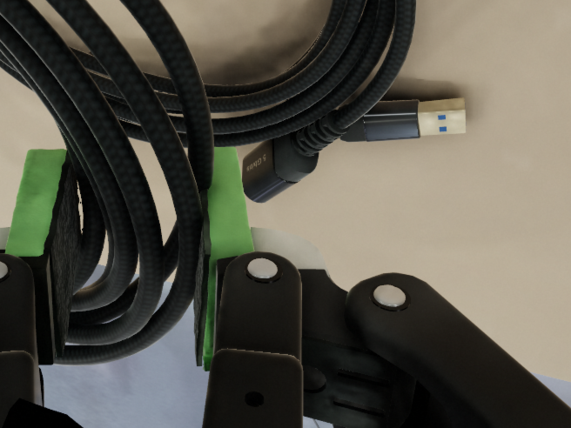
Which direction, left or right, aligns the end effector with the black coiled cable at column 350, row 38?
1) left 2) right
2

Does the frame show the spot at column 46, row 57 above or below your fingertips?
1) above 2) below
1

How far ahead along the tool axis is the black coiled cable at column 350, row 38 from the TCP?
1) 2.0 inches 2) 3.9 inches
1

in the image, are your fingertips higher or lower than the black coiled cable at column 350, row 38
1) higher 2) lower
2

